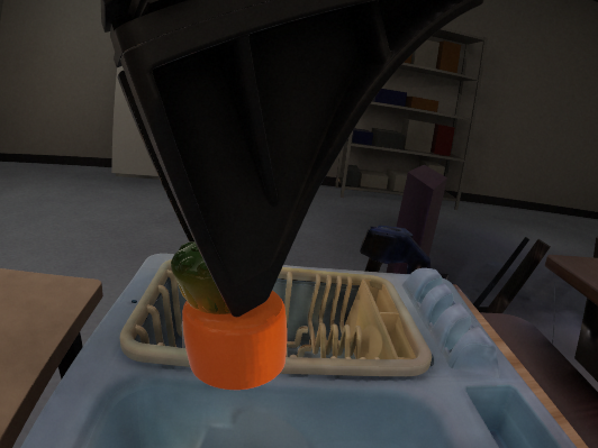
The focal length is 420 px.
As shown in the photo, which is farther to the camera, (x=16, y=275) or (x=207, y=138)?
(x=16, y=275)

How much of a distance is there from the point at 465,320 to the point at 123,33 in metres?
0.255

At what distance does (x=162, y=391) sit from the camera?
20.8 cm

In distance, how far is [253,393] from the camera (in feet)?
0.694

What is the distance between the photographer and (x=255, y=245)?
118mm

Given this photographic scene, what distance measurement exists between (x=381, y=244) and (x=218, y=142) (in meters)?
0.439

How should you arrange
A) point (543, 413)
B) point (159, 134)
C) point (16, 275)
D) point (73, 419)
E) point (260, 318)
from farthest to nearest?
point (16, 275) > point (543, 413) > point (73, 419) > point (260, 318) > point (159, 134)

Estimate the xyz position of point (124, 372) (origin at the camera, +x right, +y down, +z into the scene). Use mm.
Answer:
(-95, 77, 204)

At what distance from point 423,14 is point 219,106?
64 millimetres

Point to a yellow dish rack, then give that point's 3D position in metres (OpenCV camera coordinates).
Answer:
[379,304], at (0.064, 0.065, 0.332)

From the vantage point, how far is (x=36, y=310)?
0.468m

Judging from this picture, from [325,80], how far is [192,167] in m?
0.042

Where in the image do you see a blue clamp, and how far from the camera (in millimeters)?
[402, 249], 521 millimeters

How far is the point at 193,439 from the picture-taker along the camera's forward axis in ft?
0.696

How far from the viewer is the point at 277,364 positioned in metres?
0.136

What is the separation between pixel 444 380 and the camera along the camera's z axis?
0.222m

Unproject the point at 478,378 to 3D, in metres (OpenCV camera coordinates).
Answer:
(0.104, 0.092, 0.223)

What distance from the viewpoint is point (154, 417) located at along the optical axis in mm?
209

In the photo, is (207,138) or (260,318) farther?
(260,318)
